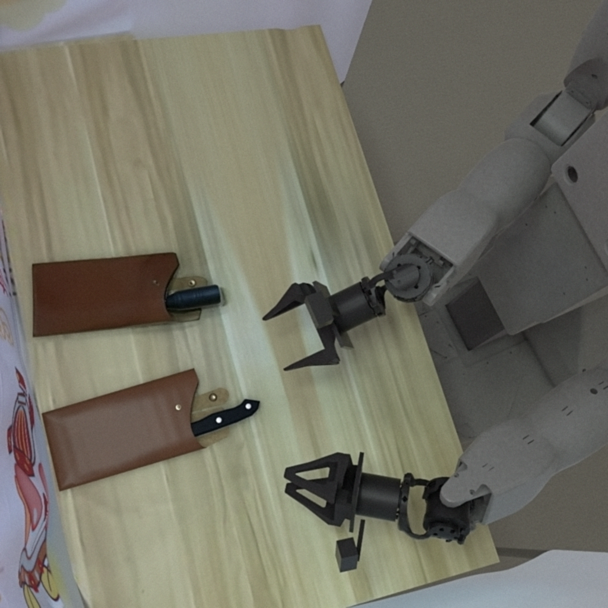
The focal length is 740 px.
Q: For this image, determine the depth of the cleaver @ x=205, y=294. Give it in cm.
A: 114.0
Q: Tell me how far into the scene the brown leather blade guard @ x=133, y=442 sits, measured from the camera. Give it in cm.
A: 108.3
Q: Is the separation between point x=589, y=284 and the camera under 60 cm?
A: nope
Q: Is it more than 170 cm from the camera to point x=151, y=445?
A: nope
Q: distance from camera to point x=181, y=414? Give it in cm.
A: 110.2
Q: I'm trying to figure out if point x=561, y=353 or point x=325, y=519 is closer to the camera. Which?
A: point x=325, y=519
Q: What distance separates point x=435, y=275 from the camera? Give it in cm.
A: 109.3
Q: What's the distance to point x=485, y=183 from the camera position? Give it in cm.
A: 109.7
